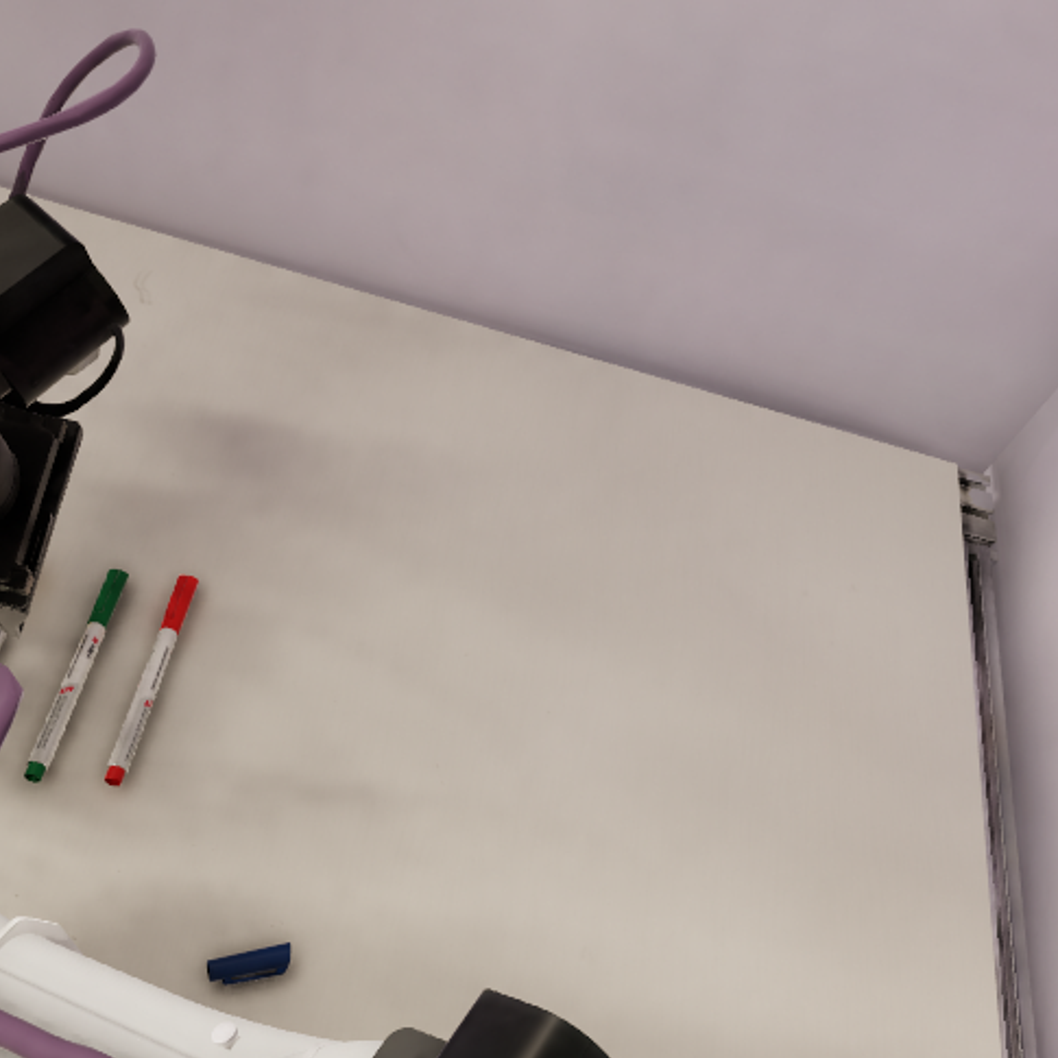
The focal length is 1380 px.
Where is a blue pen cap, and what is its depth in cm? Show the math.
Pixel: (275, 958)
Edge pixels: (207, 974), (289, 957)
Apparent span = √((289 − 207)² + (974 − 957)²) = 84 px
Actual span ≈ 4.1 cm
Distance from the camera = focal length × actual span ÷ apparent span = 1380 × 4.1 ÷ 84 = 67.4 cm
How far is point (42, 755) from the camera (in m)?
0.728
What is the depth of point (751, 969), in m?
0.768
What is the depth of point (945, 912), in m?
0.823
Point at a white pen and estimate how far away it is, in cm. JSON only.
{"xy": [155, 672], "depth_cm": 77.4}
